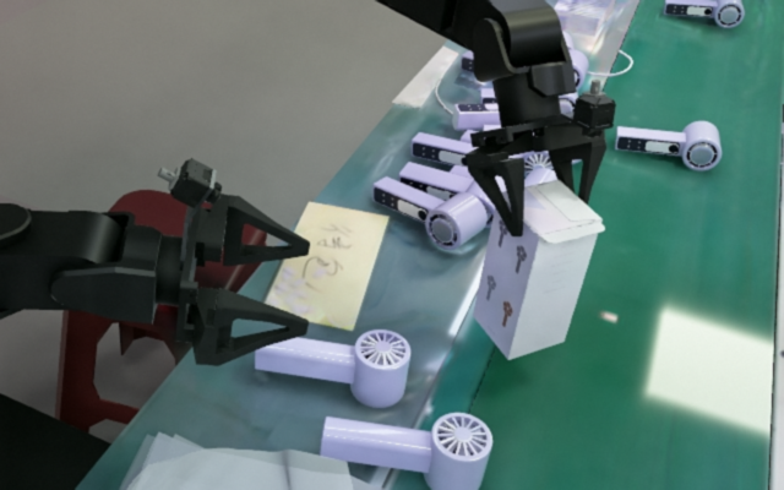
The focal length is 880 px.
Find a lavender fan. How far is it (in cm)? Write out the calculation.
Location: (390, 352)
Edges: (254, 368), (407, 368)
Size in pixels = 407 - 254 = 153 px
Real size ≈ 15.7 cm
Depth = focal length · real size / size in pixels = 880 · 15.7 / 153 = 90.3 cm
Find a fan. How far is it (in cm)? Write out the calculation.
Location: (466, 219)
Edges: (388, 207), (485, 226)
Size in pixels = √((485 - 388)² + (226 - 207)²) = 99 px
Real size ≈ 13.3 cm
Depth = focal length · real size / size in pixels = 880 · 13.3 / 99 = 118.2 cm
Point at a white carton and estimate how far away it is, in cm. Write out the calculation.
Location: (533, 270)
Edges: (501, 351), (563, 182)
Size in pixels = √((563 - 501)² + (351 - 182)²) = 180 px
Real size ≈ 18.2 cm
Depth = focal length · real size / size in pixels = 880 · 18.2 / 180 = 89.0 cm
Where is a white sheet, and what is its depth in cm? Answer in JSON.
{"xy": [173, 450], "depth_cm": 78.1}
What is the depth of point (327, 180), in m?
2.530
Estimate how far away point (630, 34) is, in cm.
171.7
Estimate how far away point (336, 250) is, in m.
1.085
